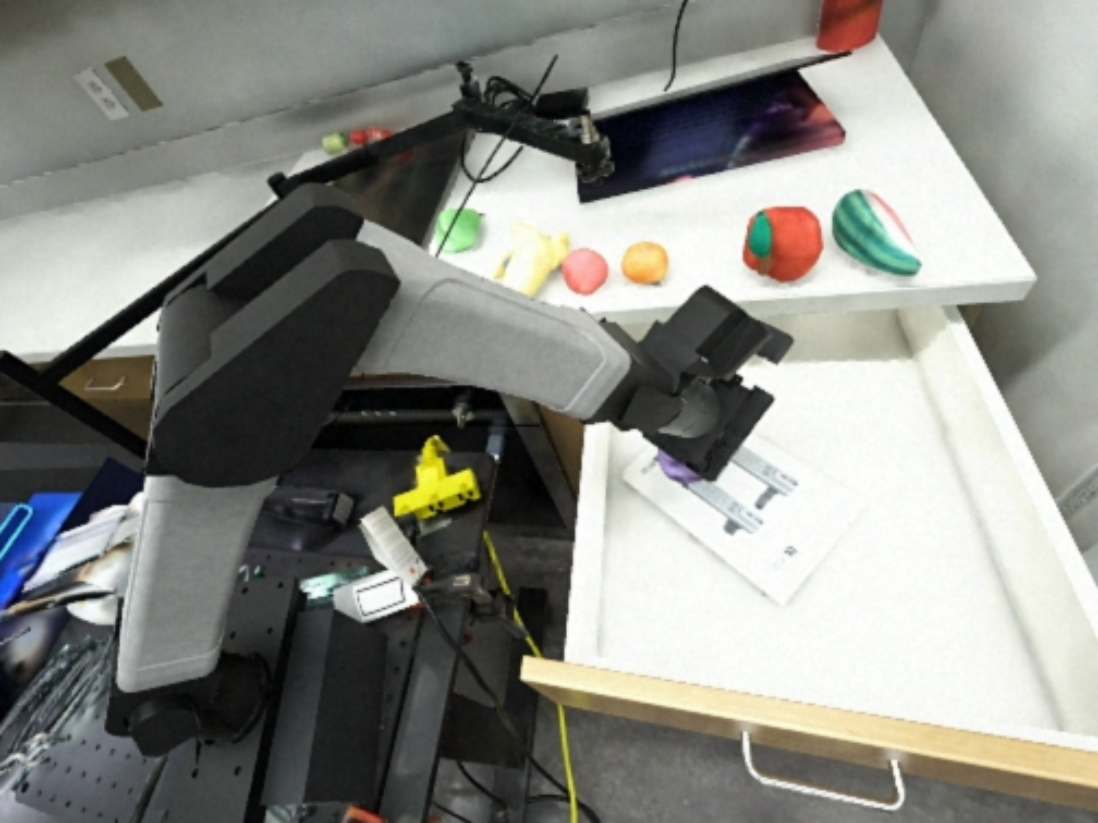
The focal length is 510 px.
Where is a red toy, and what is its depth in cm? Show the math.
Location: (778, 255)
Opposite edges: (783, 207), (783, 282)
Size in the image = 282 - 207 = 75 px
Physical size: about 7.7 cm
Depth = focal length * physical size / size in the image = 510 * 7.7 / 75 = 52.4 cm
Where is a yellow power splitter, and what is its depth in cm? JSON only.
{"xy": [438, 480], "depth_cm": 65.2}
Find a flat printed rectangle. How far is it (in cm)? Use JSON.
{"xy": [772, 501], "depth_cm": 57.0}
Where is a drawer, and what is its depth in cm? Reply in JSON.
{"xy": [981, 686], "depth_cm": 43.1}
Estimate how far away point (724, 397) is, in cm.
47.1
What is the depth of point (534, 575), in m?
1.310
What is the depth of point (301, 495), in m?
0.698
